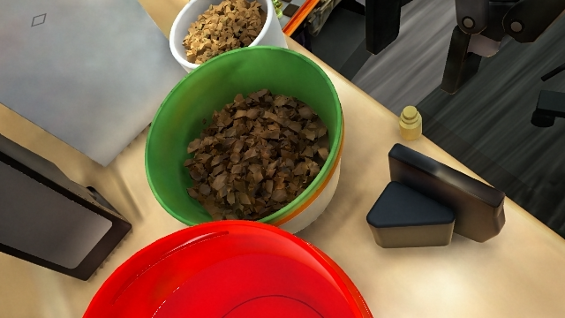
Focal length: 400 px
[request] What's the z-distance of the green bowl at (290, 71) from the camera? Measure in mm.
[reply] 256 millimeters
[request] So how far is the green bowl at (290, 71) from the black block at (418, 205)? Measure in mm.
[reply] 116 millimeters
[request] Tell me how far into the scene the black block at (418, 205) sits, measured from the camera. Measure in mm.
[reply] 198 millimeters
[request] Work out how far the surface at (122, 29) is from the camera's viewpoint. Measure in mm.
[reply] 282 millimeters
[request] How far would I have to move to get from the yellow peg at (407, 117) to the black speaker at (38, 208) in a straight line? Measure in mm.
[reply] 228 millimeters
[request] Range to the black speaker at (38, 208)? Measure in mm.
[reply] 240 millimeters
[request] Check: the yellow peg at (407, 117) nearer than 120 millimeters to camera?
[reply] No
